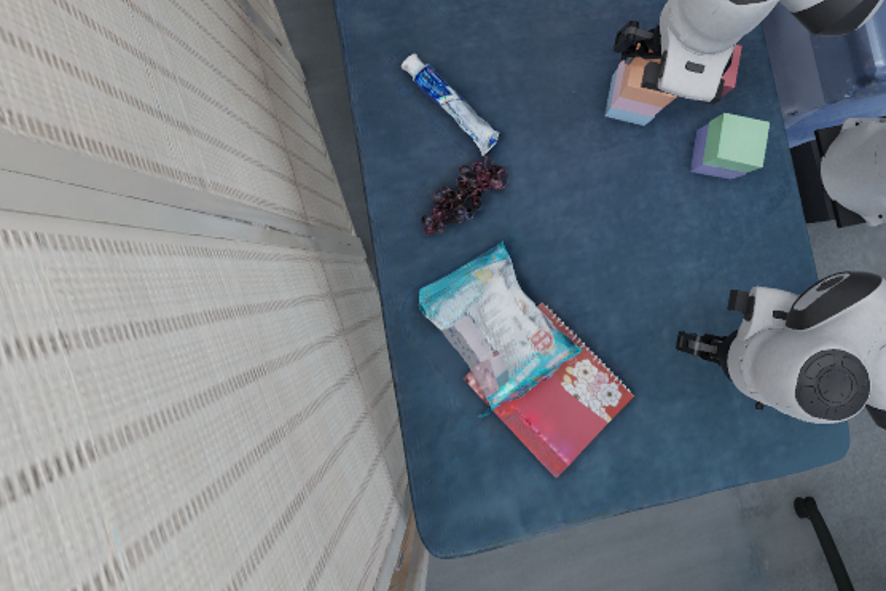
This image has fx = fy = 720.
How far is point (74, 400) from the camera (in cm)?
41.7
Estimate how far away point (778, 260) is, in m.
1.21
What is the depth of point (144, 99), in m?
0.71
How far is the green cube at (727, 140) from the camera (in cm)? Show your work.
Actual span ≈ 8.8 cm
Edges: (707, 137), (764, 148)
Apparent span = sqrt((764 - 707)^2 + (148 - 137)^2) = 58 px
Distance = focal length * actual span / apparent span = 720 * 8.8 / 58 = 109.2 cm
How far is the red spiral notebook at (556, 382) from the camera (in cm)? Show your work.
Actual span ≈ 17.2 cm
Edges: (510, 429), (588, 350)
Apparent span = sqrt((588 - 510)^2 + (429 - 350)^2) = 111 px
Distance = focal length * actual span / apparent span = 720 * 17.2 / 111 = 111.6 cm
